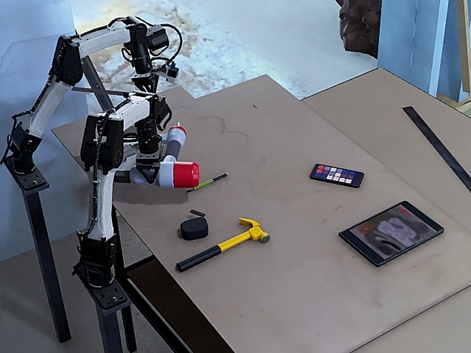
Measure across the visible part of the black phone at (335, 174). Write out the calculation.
Real size ≈ 16.0 cm
Endpoints: (312, 170), (362, 180)
Size in the image = sqrt((362 - 312)^2 + (180 - 170)^2) = 51 px
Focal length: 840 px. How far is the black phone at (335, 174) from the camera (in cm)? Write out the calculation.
Distance from the camera = focal length * real size / size in the image = 840 * 16.0 / 51 = 263.5 cm
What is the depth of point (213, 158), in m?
2.715
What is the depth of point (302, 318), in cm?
215.1
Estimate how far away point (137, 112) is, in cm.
222.4
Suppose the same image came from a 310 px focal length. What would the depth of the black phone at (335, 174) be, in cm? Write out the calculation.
Distance from the camera = focal length * real size / size in the image = 310 * 16.0 / 51 = 97.3 cm
